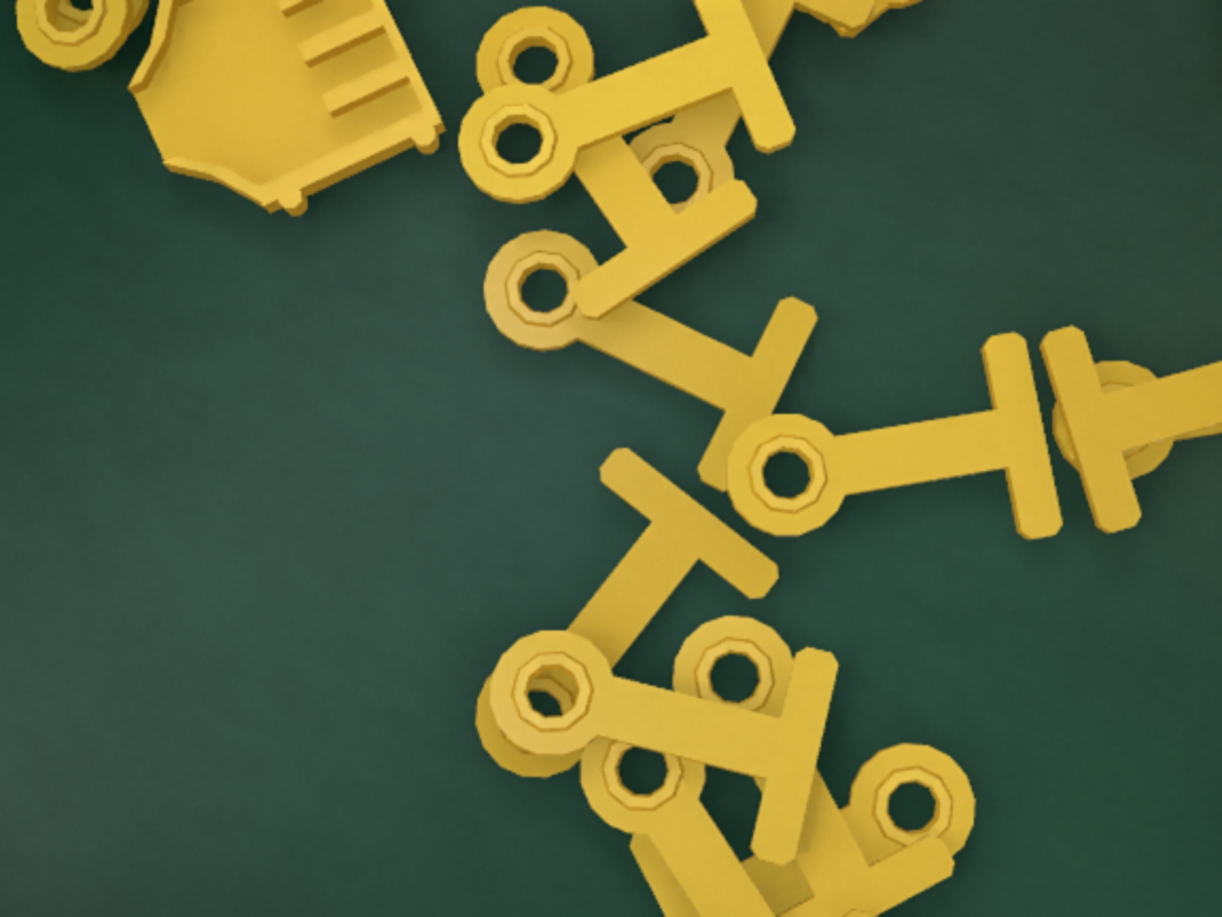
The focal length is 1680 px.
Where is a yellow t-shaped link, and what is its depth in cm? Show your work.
Location: (766, 378)
Opposite edges: (491, 261), (776, 403)
Size in the image = √((776 − 491)² + (403 − 261)²) = 318 px
Actual size ≈ 5.4 cm
Depth = focal length × actual size ÷ size in the image = 1680 × 5.4 ÷ 318 = 28.5 cm
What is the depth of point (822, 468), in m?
0.276
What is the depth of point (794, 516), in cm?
27.5
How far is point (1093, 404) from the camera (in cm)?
27.6
